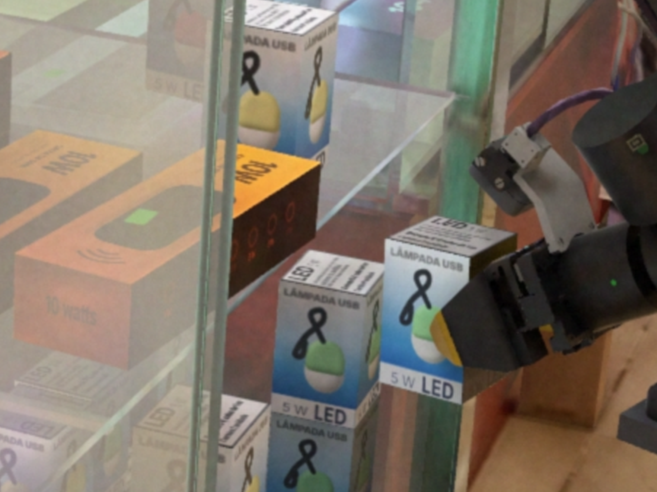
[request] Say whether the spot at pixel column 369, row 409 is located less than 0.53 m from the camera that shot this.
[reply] nope
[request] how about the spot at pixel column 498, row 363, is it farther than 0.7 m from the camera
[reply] yep
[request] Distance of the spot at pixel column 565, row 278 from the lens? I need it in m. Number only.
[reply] 1.155
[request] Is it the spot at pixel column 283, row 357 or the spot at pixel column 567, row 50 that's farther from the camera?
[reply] spot at pixel column 567, row 50
